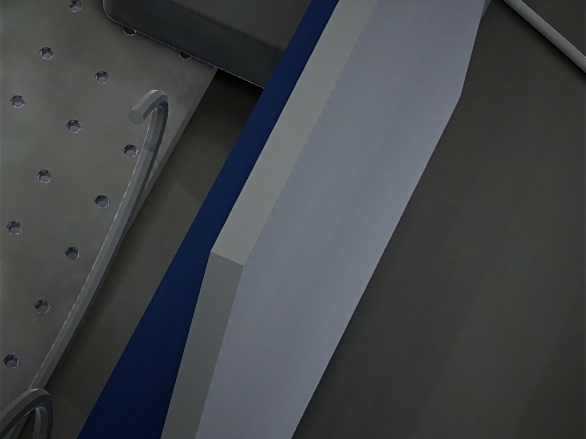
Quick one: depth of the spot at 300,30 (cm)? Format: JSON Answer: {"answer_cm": 68.8}
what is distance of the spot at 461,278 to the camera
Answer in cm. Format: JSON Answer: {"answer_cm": 85.0}
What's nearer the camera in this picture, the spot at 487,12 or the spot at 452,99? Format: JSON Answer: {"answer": "spot at 452,99"}
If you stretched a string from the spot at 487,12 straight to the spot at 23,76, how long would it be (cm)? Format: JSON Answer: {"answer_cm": 19.8}
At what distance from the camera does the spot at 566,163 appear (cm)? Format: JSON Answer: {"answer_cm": 87.6}
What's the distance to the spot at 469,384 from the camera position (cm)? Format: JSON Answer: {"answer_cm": 83.0}
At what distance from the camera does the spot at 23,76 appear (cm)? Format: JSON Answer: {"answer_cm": 87.0}
